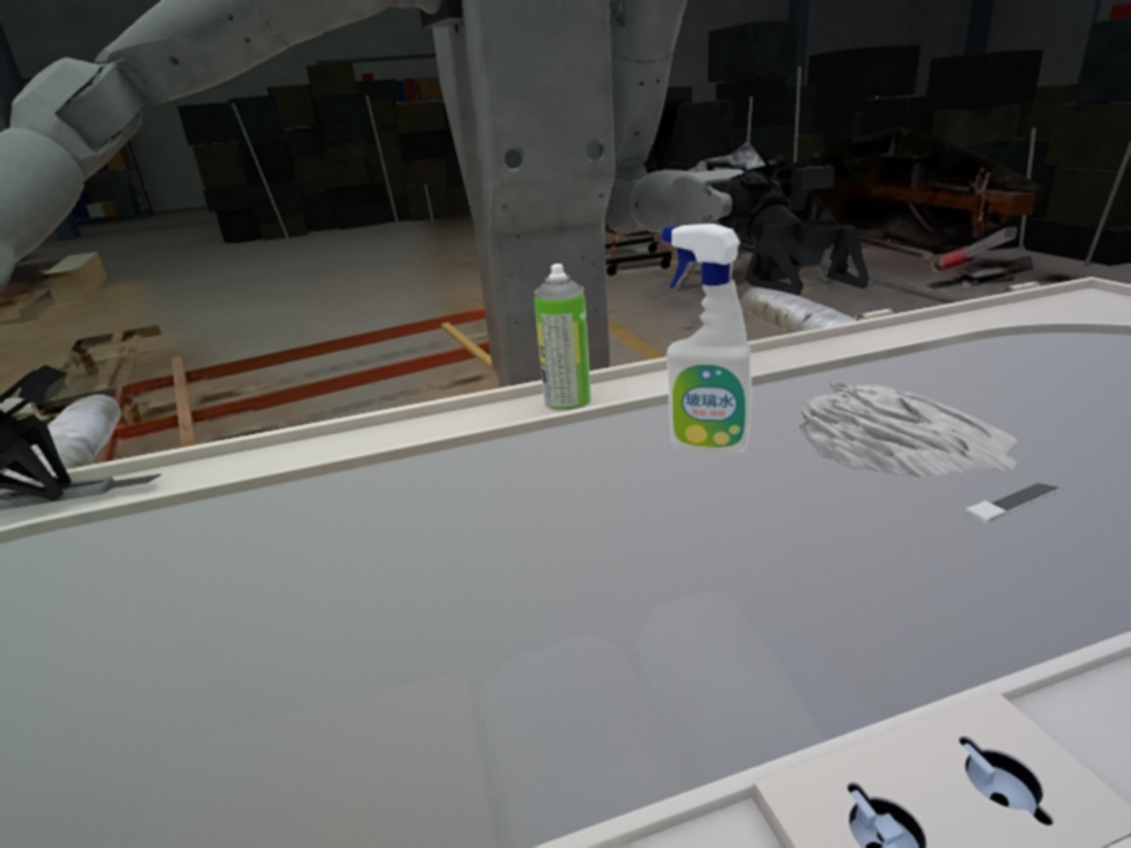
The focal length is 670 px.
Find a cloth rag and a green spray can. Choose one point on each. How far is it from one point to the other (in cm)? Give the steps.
Cloth rag: at (888, 423), depth ≈ 72.5 cm
Green spray can: at (552, 311), depth ≈ 83.6 cm
Gap across the image ≈ 39.1 cm
Depth gap = 83.6 − 72.5 = 11.1 cm
Straight-line distance = √(gap across the image² + depth gap²) = √(39.1² + 11.1²) = 40.6 cm
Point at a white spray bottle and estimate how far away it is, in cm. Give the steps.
Pixel: (723, 399)
Edge pixels: (709, 285), (709, 453)
Size in pixels = 453 − 285 = 168 px
Physical size ≈ 19.0 cm
Depth = focal length × physical size ÷ size in pixels = 670 × 19.0 ÷ 168 = 75.8 cm
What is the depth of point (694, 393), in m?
0.740
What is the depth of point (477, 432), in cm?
83.6
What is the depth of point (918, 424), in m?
0.717
